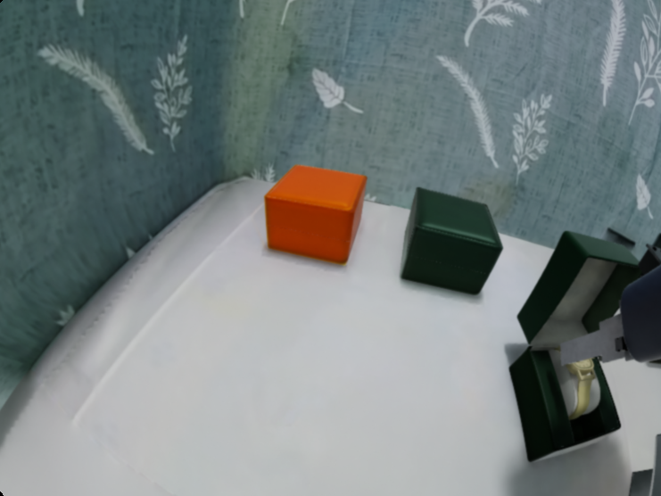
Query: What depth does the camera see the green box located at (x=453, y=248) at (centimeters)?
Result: About 28.2 cm.
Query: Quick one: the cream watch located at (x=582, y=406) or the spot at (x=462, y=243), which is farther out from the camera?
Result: The spot at (x=462, y=243).
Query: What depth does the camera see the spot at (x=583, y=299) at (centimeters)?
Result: About 21.2 cm.
